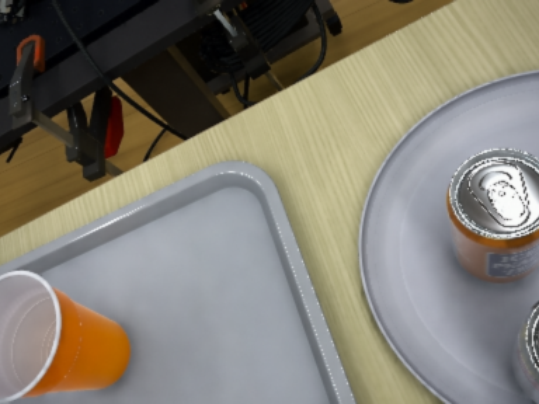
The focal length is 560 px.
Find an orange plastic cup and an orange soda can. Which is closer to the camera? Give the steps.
Orange plastic cup: at (3, 320), depth ≈ 44.1 cm
Orange soda can: at (494, 215), depth ≈ 31.0 cm
Comparison: 31.0 < 44.1
Answer: orange soda can
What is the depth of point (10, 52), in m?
0.575
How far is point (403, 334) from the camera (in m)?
0.399
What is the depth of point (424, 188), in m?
0.435
